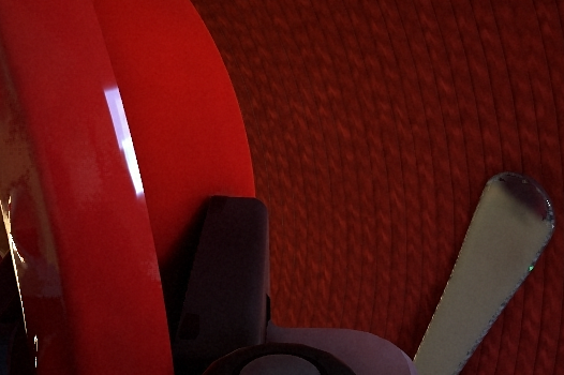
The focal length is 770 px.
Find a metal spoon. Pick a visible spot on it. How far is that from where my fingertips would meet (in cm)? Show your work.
Where the fingertips would meet: at (166, 262), depth ≈ 9.6 cm
Metal spoon: at (473, 285), depth ≈ 15.9 cm
Ahead = object depth − fingertip depth = 15.9 − 9.6 = 6.3 cm
Right of the fingertips ≈ 5.4 cm
Down from the fingertips ≈ 1.4 cm
Distance = √(ahead² + right² + down²) = √(6.3² + 5.4² + 1.4²) = 8.4 cm
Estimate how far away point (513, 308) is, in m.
0.16
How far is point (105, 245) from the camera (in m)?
0.05
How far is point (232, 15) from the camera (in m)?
0.20
